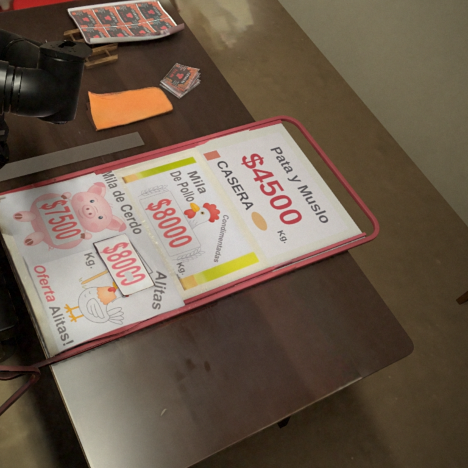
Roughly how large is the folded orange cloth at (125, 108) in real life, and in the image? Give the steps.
Physical size ≈ 24.5 cm
Edge pixels: (86, 111), (172, 105)
Size in pixels = sqrt((172 - 86)^2 + (111 - 105)^2) = 86 px
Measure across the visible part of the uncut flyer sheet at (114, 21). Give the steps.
Physical size ≈ 30.5 cm
Edge pixels: (77, 25), (170, 17)
Size in pixels = sqrt((170 - 77)^2 + (25 - 17)^2) = 93 px
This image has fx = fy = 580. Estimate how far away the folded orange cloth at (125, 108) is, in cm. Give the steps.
Distance = focal length * physical size / size in pixels = 580 * 24.5 / 86 = 165.2 cm
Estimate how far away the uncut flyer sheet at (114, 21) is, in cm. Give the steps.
Distance = focal length * physical size / size in pixels = 580 * 30.5 / 93 = 190.2 cm
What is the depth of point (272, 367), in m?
1.273
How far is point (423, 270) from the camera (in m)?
2.433
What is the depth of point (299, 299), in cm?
137.5
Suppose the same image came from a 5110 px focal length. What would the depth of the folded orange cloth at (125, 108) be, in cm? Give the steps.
Distance = focal length * physical size / size in pixels = 5110 * 24.5 / 86 = 1455.8 cm
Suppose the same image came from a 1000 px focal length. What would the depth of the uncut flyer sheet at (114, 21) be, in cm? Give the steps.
Distance = focal length * physical size / size in pixels = 1000 * 30.5 / 93 = 328.0 cm
